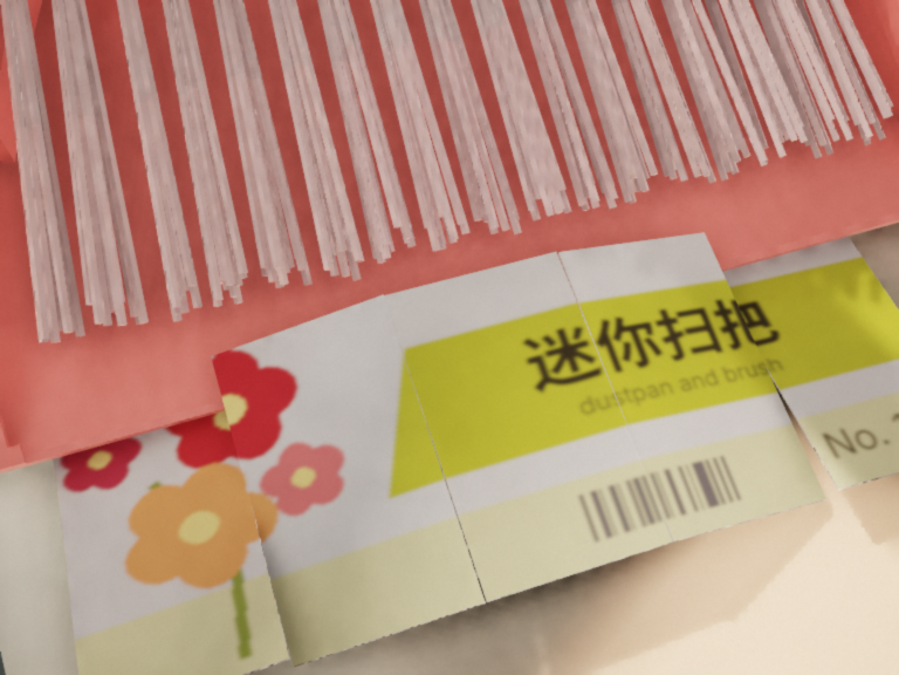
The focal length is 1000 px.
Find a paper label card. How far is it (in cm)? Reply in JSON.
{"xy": [644, 461], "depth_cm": 12.4}
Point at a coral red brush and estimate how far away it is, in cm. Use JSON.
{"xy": [88, 195], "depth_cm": 12.5}
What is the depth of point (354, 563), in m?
0.120
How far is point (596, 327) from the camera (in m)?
0.130
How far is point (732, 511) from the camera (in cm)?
12.4
